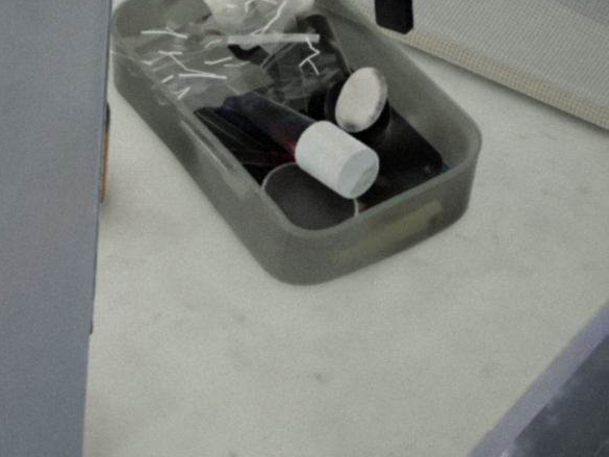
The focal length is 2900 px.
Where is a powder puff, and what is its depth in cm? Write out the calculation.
Position in the image: (355, 106)
Endpoints: (341, 90), (382, 110)
Span in the image = √((382 − 341)² + (110 − 90)²) = 46 px
Real span ≈ 2.7 cm
Distance = focal length × real span / span in the image = 2900 × 2.7 / 46 = 170.2 cm
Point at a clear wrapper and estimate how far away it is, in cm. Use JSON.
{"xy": [263, 21], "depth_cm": 174.4}
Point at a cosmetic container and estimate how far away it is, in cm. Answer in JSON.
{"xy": [333, 168], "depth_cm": 163.7}
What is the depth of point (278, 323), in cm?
163.7
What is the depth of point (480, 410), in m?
1.603
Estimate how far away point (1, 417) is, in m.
0.824
